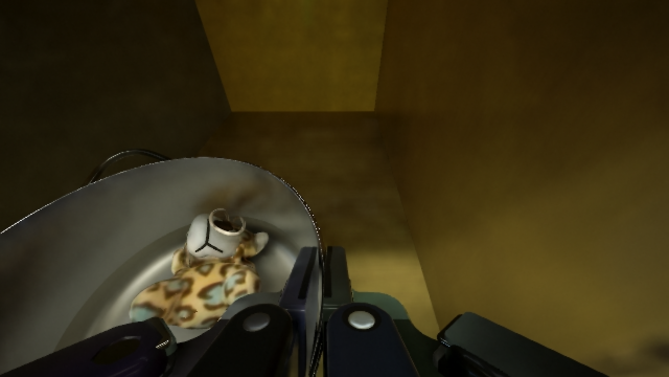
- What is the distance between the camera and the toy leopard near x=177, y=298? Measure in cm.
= 9.5
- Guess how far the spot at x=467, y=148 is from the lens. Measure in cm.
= 11.6
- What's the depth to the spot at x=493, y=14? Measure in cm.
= 9.7
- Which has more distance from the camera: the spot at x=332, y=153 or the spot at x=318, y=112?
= spot at x=318, y=112
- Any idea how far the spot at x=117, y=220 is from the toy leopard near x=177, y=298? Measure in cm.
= 5.6
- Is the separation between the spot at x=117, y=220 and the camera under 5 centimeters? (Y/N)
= N
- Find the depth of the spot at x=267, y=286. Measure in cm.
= 12.8
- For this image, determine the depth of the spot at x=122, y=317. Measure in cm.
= 11.8
